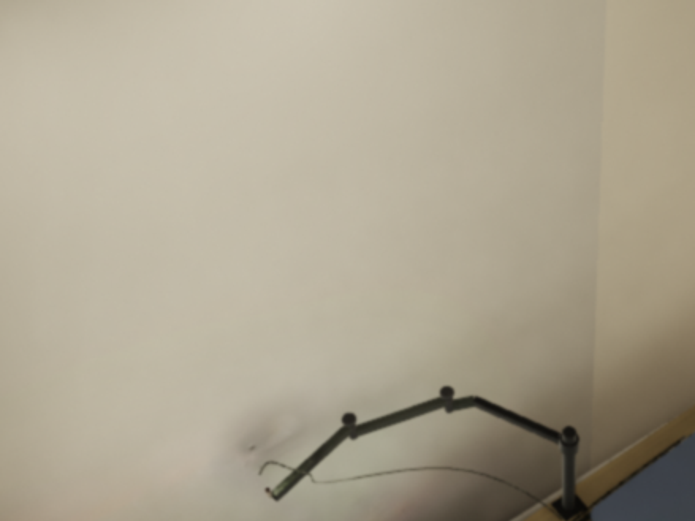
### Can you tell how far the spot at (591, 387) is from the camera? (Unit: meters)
About 2.98 m.

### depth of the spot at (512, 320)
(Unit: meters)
About 2.55 m.

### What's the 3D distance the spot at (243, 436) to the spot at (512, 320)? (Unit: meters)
About 0.76 m.

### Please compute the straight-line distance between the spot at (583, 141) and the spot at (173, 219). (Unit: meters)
About 0.99 m.

